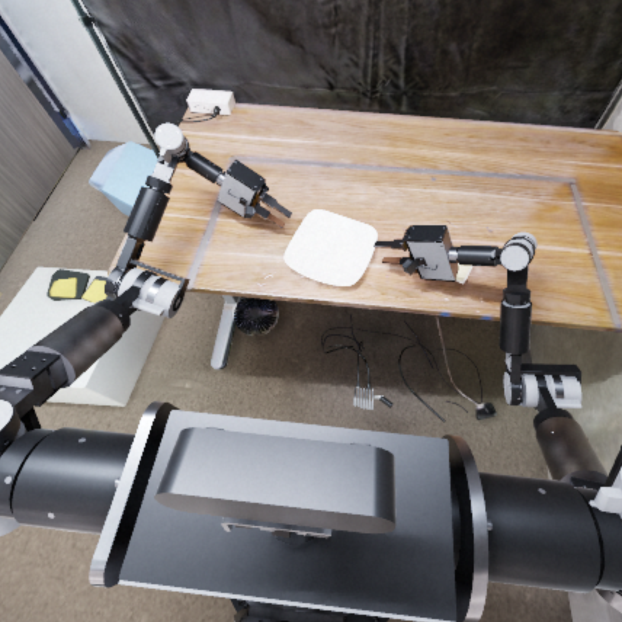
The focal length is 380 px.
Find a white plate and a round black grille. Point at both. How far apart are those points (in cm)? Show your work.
White plate: pixel (330, 244), depth ≈ 100.1 cm
Round black grille: pixel (255, 314), depth ≈ 175.7 cm
Difference across the image ≈ 45.4 cm
Depth difference = 175.7 - 100.1 = 75.6 cm
Total distance = √(difference across the image² + depth difference²) = √(45.4² + 75.6²) = 88.2 cm
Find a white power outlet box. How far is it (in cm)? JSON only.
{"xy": [198, 98], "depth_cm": 124.8}
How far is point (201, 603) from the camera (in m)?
1.293
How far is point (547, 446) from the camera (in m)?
0.694
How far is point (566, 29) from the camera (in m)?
1.050
